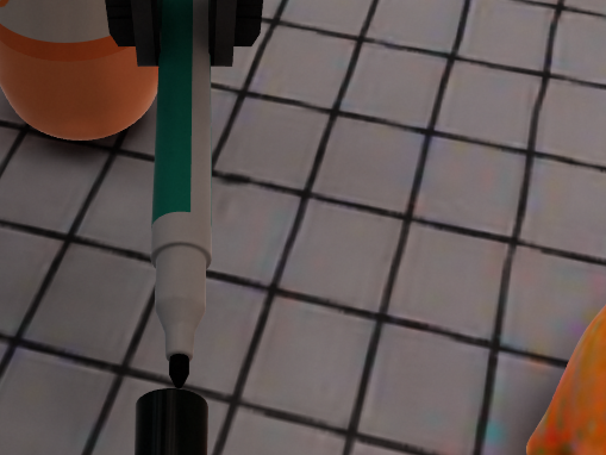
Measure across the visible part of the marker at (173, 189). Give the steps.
Actual size ≈ 1.4 cm
Edges: (153, 189), (211, 189)
Apparent size = 211 - 153 = 58 px
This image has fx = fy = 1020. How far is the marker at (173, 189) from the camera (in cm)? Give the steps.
Distance from the camera = focal length * actual size / apparent size = 1020 * 1.4 / 58 = 24.6 cm
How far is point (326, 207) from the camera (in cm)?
37.6
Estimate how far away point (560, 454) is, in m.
0.288
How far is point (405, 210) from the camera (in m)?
0.375
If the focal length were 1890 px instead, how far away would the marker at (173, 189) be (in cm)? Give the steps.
Distance from the camera = focal length * actual size / apparent size = 1890 * 1.4 / 58 = 45.6 cm
